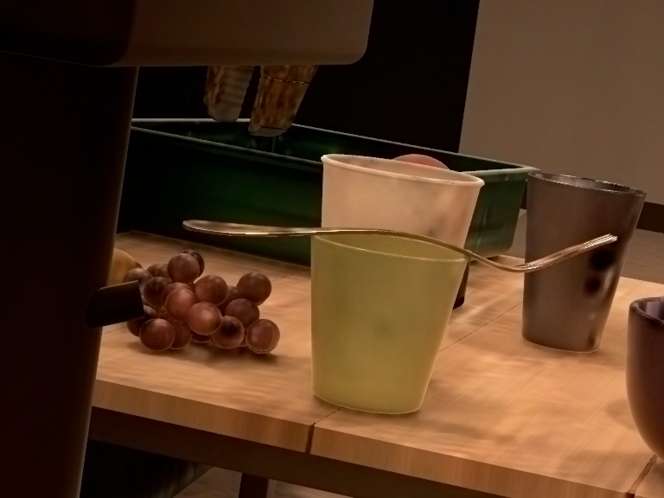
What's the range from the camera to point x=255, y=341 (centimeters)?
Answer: 102.2
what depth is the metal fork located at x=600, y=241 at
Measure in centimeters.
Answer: 94.5
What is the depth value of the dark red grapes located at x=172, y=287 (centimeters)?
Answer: 102.9
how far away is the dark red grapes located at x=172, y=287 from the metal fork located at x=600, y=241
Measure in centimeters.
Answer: 23.1
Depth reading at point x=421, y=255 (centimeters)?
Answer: 98.4
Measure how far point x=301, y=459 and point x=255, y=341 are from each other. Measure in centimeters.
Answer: 10.2
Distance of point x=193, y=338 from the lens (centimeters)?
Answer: 104.4
